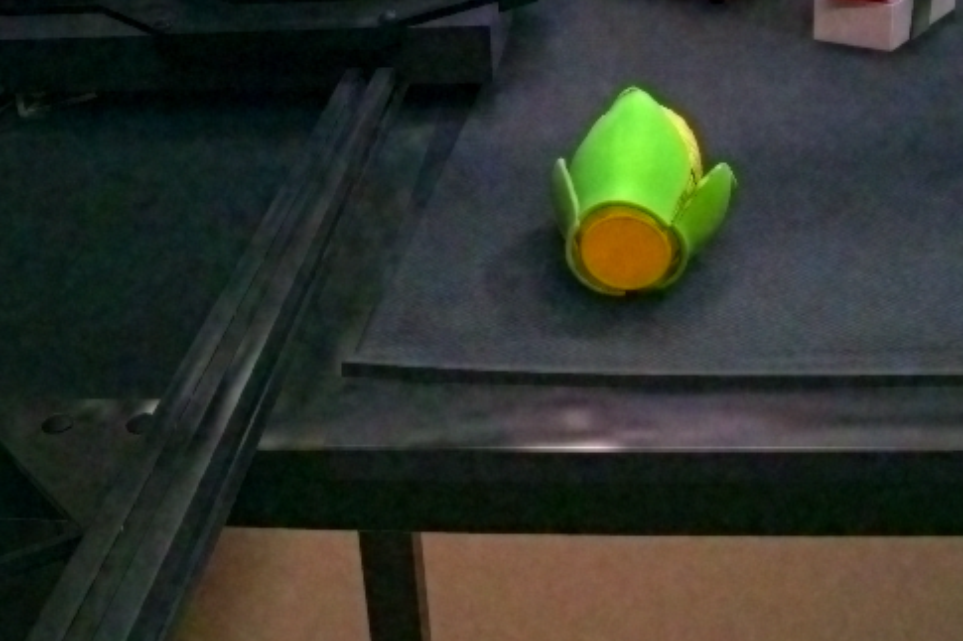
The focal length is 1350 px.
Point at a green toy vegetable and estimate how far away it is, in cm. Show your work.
Location: (638, 179)
Endpoints: (572, 271), (684, 144)
Size in pixels = √((684 − 572)² + (271 − 144)²) = 169 px
Physical size ≈ 5.0 cm
Distance = focal length × physical size ÷ size in pixels = 1350 × 5.0 ÷ 169 = 39.9 cm
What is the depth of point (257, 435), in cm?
33.5
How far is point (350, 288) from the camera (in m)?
0.412
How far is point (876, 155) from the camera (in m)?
0.475
